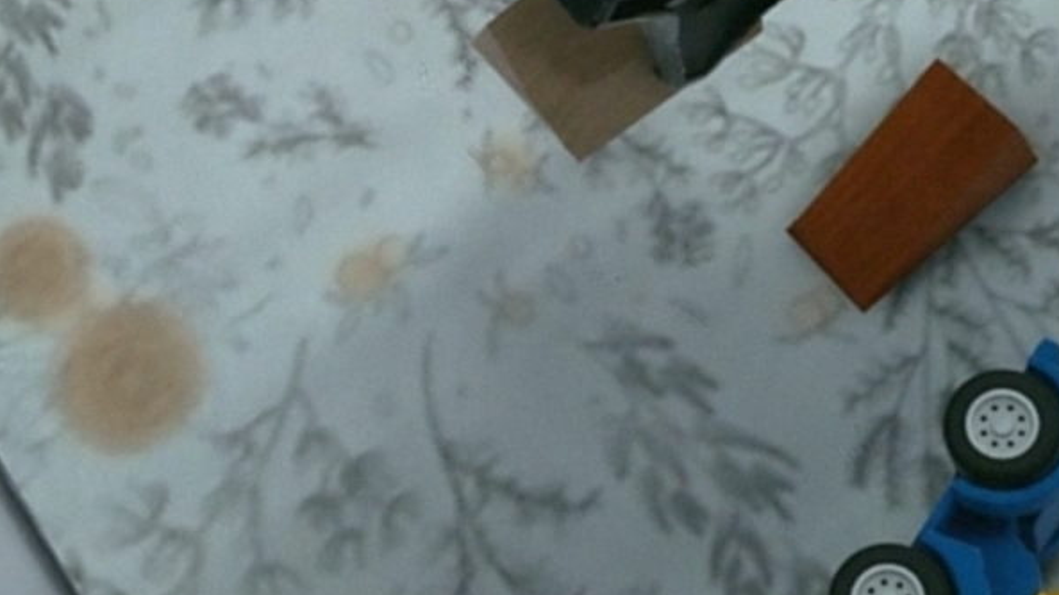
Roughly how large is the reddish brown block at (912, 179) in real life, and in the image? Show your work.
True size ≈ 6.0 cm
Opposite edges: (819, 267), (992, 105)
Size in pixels = sqrt((992 - 819)^2 + (267 - 105)^2) = 237 px
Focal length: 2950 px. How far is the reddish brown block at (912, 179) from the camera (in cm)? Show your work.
Distance from the camera = focal length * true size / size in pixels = 2950 * 6.0 / 237 = 74.7 cm
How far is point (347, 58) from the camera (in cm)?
79.0
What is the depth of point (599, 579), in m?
0.72
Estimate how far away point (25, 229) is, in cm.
78.2
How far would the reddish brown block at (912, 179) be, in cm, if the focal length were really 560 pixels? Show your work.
Distance from the camera = focal length * true size / size in pixels = 560 * 6.0 / 237 = 14.2 cm
